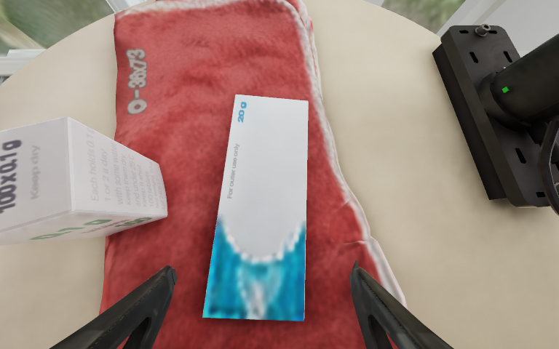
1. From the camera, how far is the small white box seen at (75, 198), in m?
0.068 metres
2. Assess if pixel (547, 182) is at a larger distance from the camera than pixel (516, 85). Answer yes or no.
No
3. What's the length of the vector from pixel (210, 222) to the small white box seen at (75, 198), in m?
0.073 metres
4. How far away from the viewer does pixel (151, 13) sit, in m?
0.180 metres
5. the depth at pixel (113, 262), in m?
0.114 metres
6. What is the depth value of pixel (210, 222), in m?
0.131 metres
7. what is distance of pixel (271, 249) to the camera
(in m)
0.113 metres
